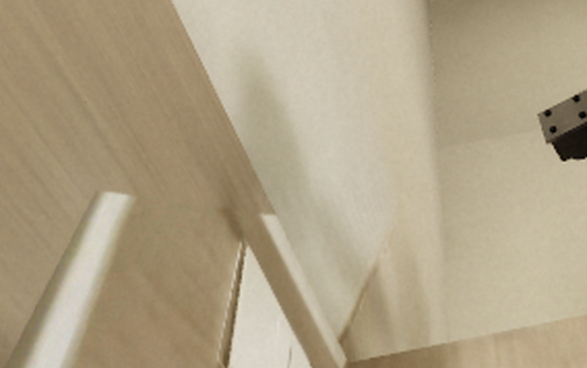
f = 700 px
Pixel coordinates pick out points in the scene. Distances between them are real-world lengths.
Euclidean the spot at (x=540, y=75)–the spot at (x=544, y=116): 1.87 m
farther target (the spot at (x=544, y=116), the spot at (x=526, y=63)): The spot at (x=526, y=63)
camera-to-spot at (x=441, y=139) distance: 2.02 m
